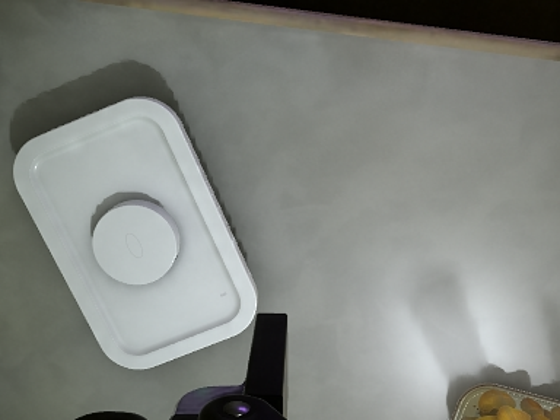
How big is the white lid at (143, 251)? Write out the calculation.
Real size ≈ 15.9 cm
Edges: (81, 116), (189, 352)
Size in the image = √((189 - 81)² + (352 - 116)²) = 260 px
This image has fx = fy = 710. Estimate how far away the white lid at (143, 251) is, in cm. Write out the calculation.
Depth = focal length · real size / size in the image = 710 · 15.9 / 260 = 43.4 cm
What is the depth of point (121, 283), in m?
0.438
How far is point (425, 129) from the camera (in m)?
0.450
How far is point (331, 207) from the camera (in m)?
0.461
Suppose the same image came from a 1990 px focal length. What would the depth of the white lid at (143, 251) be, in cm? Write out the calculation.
Depth = focal length · real size / size in the image = 1990 · 15.9 / 260 = 121.7 cm
